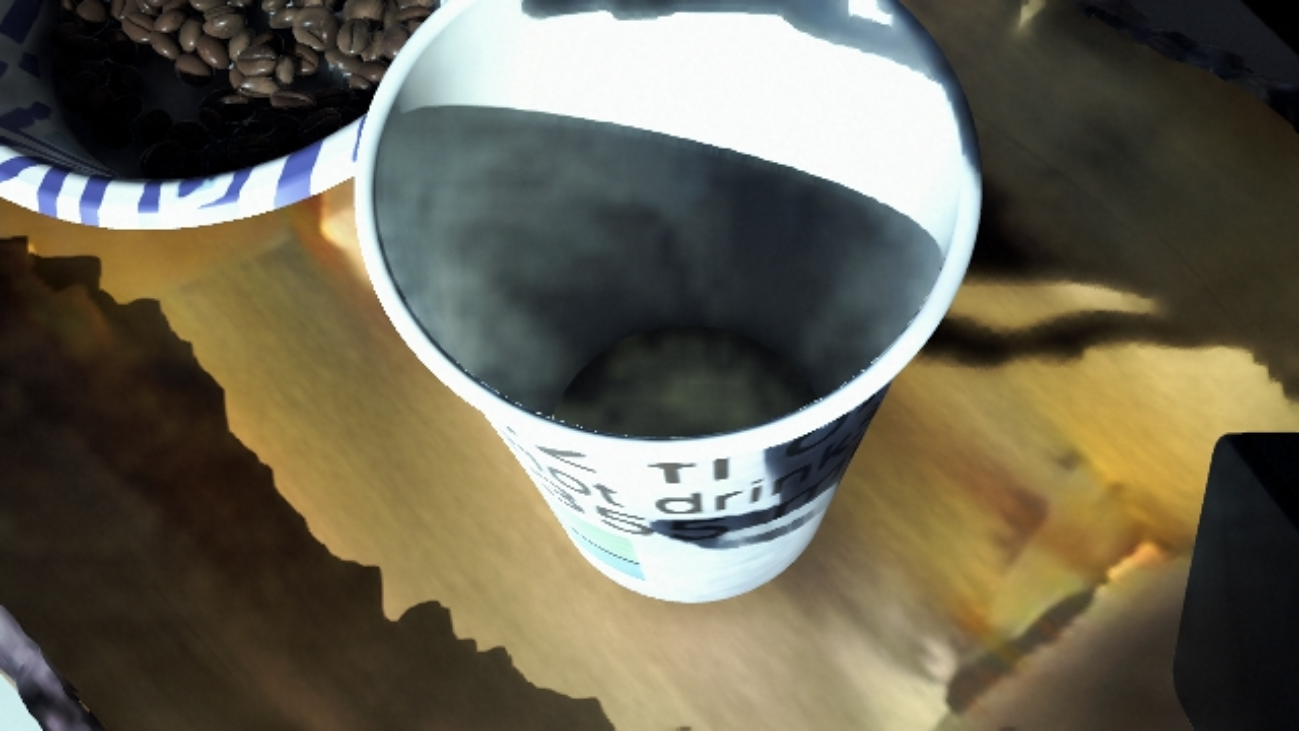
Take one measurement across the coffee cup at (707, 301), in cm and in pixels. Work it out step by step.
True span ≈ 7.6 cm
Opposite edges: (381, 301), (951, 301)
Span in pixels = 951 − 381 = 570 px
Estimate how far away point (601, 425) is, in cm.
29.8
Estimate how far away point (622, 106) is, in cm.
24.8
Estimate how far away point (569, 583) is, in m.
0.29
